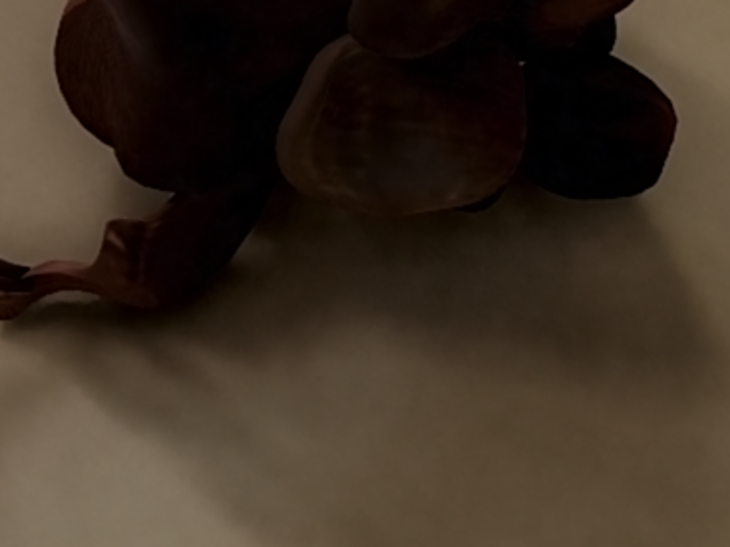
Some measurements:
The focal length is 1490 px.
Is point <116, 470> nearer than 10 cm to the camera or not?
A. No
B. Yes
A

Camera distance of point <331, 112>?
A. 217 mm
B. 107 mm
A

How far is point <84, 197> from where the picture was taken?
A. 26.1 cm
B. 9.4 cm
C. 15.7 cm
A

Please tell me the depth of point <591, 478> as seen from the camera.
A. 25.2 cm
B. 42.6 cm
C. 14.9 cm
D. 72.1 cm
A

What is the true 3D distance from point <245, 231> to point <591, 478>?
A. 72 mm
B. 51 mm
A

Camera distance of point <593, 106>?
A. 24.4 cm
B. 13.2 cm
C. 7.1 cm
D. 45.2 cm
A

